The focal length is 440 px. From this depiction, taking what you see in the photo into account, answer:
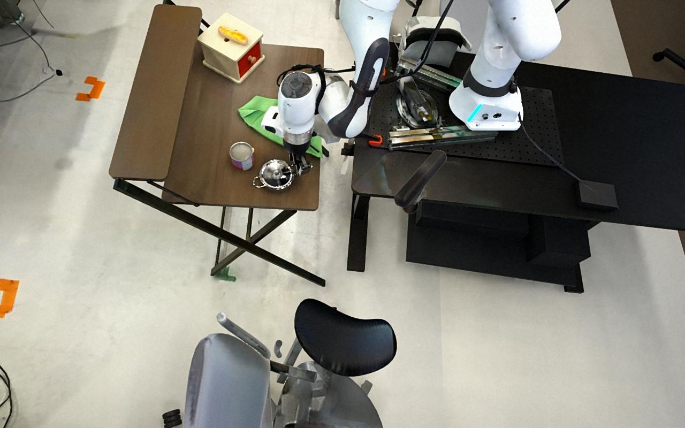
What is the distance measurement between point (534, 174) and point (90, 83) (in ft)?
7.036

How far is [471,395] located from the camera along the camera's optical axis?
1775 millimetres

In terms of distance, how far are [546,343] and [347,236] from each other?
984 millimetres

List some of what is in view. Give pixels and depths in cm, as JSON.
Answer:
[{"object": "yellow toy bread", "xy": [231, 33], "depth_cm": 135.5}, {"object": "silver lid", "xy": [280, 169], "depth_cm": 128.3}]

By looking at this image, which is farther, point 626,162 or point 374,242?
point 374,242

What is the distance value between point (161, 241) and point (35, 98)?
102.9 cm

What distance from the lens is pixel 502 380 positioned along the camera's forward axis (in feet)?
5.952

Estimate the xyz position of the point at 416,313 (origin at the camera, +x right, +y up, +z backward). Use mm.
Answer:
(321, -430, -1898)

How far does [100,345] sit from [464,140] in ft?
5.092

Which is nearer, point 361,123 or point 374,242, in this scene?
point 361,123

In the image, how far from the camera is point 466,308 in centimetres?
193.1

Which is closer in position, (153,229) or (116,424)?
(116,424)

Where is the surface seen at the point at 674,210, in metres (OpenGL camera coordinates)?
(0.996, 0.010, -1.314)

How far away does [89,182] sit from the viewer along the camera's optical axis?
1997mm

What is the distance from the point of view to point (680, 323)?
2010 millimetres

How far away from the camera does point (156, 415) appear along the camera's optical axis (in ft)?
5.333

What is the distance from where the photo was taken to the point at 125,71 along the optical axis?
7.505 ft

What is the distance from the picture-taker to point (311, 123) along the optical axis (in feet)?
3.506
